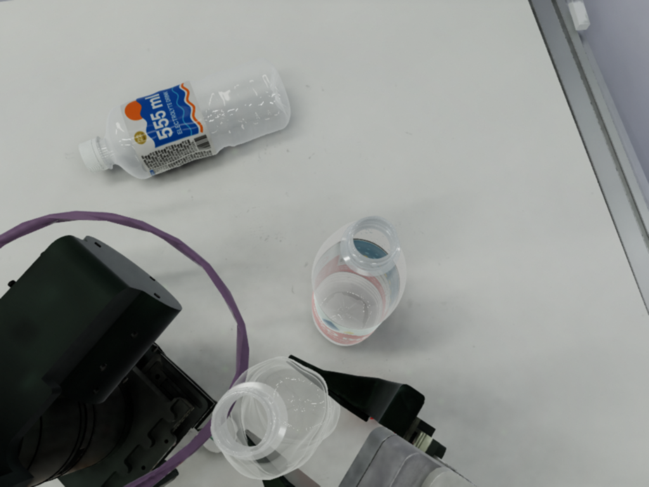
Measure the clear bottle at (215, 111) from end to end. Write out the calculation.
Physical span ≈ 18.6 cm
Endpoints: (95, 154), (284, 88)
Apparent span = √((284 − 95)² + (154 − 88)²) = 200 px
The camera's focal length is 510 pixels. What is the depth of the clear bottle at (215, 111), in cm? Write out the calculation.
Distance from the camera = focal length × physical span ÷ apparent span = 510 × 18.6 ÷ 200 = 47.4 cm
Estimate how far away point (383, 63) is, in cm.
56.4
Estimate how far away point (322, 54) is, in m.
0.566
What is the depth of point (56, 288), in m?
0.203
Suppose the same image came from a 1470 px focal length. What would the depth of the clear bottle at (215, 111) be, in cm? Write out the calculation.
Distance from the camera = focal length × physical span ÷ apparent span = 1470 × 18.6 ÷ 200 = 136.7 cm
